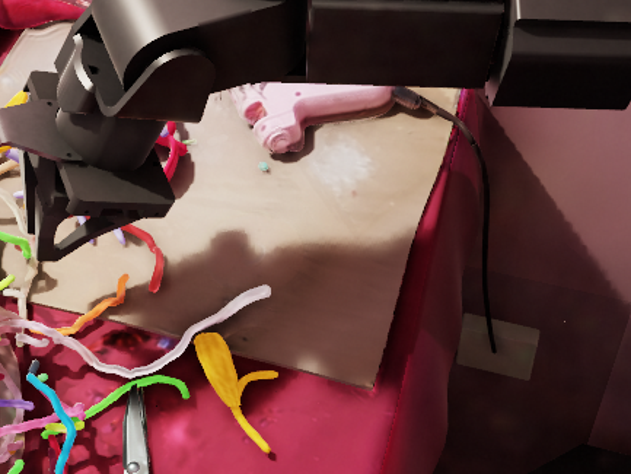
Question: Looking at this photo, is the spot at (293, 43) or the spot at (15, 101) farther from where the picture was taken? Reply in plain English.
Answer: From the camera's viewpoint, the farther of the spot at (293, 43) and the spot at (15, 101) is the spot at (15, 101).

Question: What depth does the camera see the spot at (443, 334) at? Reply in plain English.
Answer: Measured from the camera, the spot at (443, 334) is 88 cm away.

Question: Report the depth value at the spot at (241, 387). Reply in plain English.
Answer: From the lens, the spot at (241, 387) is about 77 cm away.

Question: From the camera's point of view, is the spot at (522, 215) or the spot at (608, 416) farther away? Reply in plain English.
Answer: Between the spot at (522, 215) and the spot at (608, 416), the one that lies farther from the camera is the spot at (608, 416).

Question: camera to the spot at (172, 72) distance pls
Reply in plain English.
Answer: The spot at (172, 72) sits 62 cm from the camera.

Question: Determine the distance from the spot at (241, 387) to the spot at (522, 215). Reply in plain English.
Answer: The distance from the spot at (241, 387) to the spot at (522, 215) is 36 cm.

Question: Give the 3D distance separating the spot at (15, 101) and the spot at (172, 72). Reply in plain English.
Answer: Measured point to point, the spot at (15, 101) and the spot at (172, 72) are 32 cm apart.

